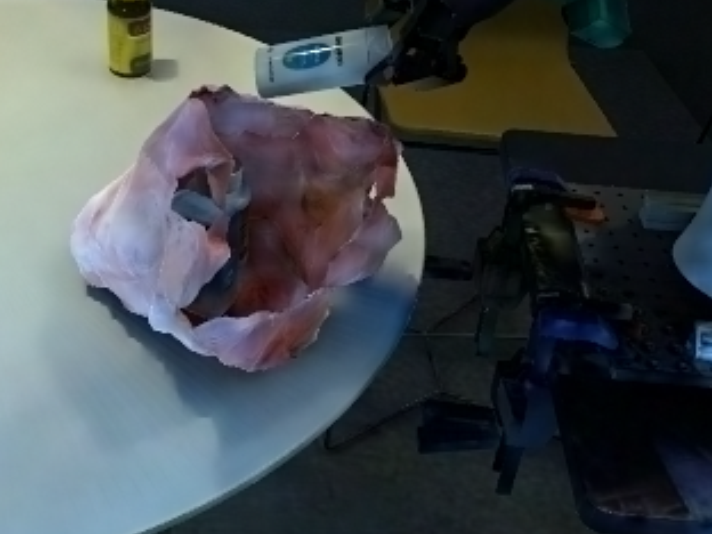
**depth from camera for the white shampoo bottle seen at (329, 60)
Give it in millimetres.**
roughly 872 millimeters

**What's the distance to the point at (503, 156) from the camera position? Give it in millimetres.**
roughly 1293 millimeters

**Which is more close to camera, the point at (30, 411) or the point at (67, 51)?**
the point at (30, 411)

